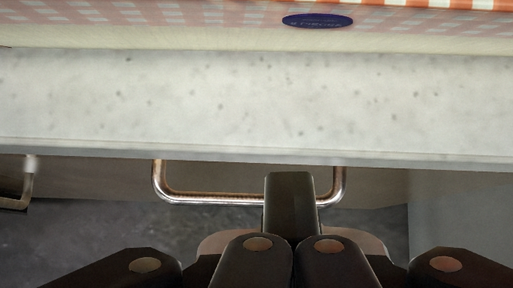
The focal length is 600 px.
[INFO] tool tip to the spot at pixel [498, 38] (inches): 3.5
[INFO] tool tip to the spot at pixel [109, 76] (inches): 4.4
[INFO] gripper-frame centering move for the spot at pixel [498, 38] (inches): right 2.6, up 1.4
